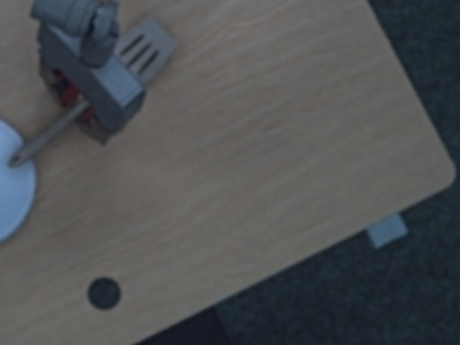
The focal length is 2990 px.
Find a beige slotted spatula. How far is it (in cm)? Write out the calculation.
Position in the image: (160, 36)
Endpoints: (127, 31), (161, 65)
Size in pixels = sqrt((161 - 127)**2 + (65 - 31)**2) = 48 px
Real size ~ 7.4 cm
Distance from the camera = focal length * real size / size in pixels = 2990 * 7.4 / 48 = 461.0 cm
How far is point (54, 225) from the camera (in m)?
4.41
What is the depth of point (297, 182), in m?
4.42
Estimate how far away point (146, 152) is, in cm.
443.3
